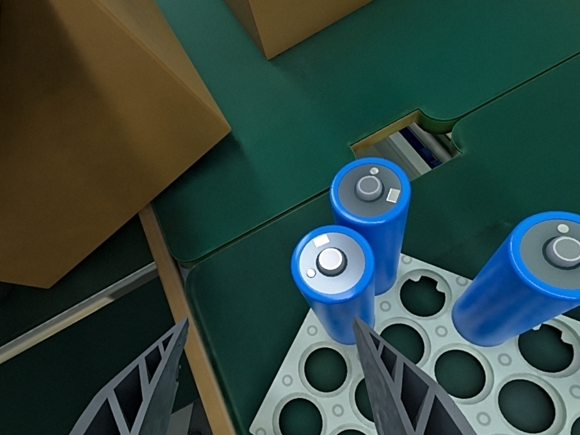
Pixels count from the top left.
The lateral offset of the blue cylindrical battery at (339,291) from the gripper fingertips is 3 centimetres right.
The separation between the fingertips and the battery at (543,243) measures 12 centimetres.
Looking through the camera, the blue cylindrical battery at (339,291) is about 17 centimetres away.
The lateral shift required before the jaws line up with the surface at (571,367) is 20 centimetres right.
